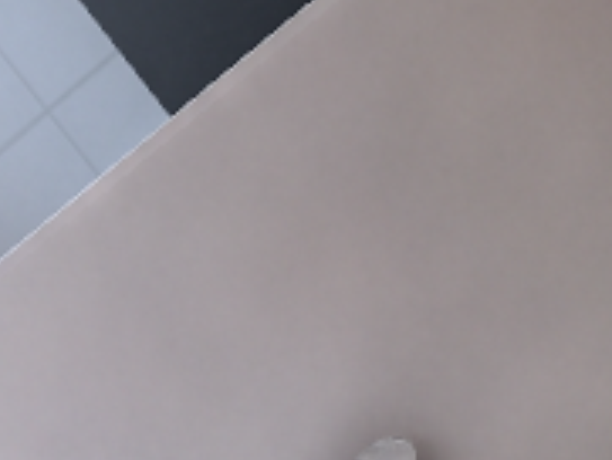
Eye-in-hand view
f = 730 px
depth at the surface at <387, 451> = 104 millimeters
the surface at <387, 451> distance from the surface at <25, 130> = 936 millimeters
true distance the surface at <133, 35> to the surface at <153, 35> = 18 millimeters
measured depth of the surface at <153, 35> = 656 millimeters
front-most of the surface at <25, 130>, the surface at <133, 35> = the surface at <133, 35>
